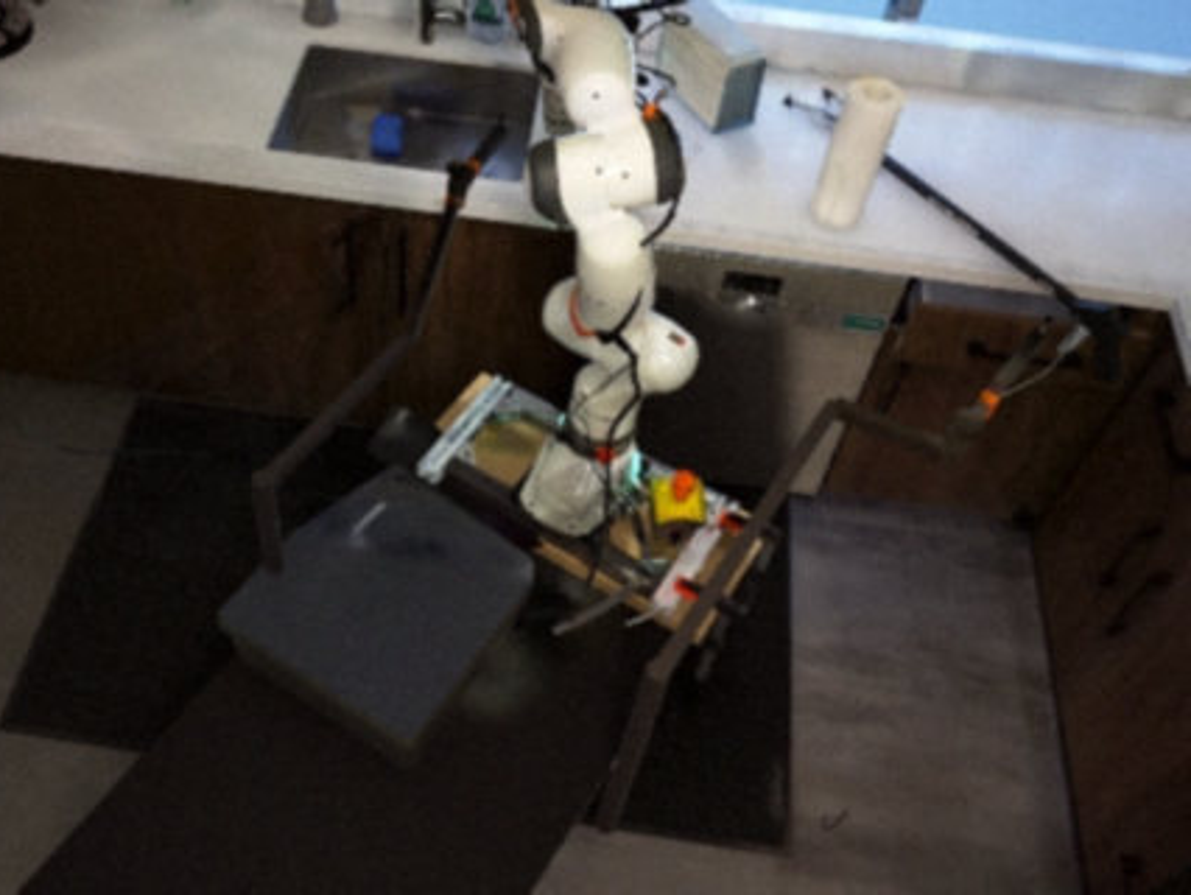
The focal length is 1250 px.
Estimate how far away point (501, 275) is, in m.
2.647
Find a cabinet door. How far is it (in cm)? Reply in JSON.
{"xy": [292, 264], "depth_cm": 271.7}
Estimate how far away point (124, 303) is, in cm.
290.1
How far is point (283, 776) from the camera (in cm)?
188.8
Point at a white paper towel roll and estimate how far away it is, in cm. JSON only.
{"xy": [862, 149], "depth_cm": 233.1}
